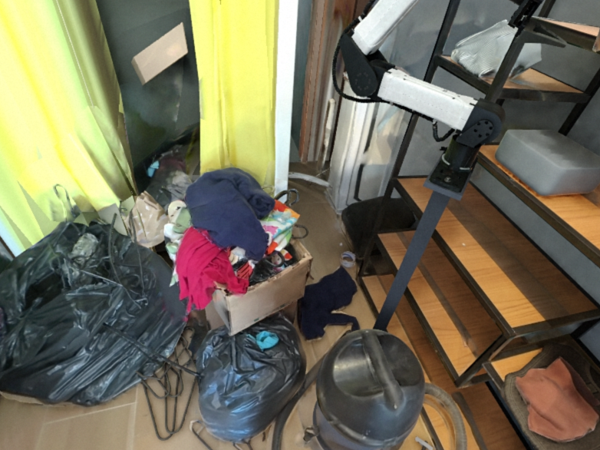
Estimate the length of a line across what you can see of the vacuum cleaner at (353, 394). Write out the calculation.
Real size ≈ 28.7 cm
Edge pixels: (316, 385), (420, 412)
Size in the image = √((420 - 316)² + (412 - 385)²) = 107 px
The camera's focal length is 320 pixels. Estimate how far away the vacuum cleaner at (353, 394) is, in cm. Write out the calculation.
Depth = focal length · real size / size in the image = 320 · 28.7 / 107 = 85.8 cm
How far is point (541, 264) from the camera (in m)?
1.022
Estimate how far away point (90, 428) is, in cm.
106.3
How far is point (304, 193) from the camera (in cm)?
221.5
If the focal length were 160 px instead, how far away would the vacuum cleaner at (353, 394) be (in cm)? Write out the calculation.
Depth = focal length · real size / size in the image = 160 · 28.7 / 107 = 42.9 cm
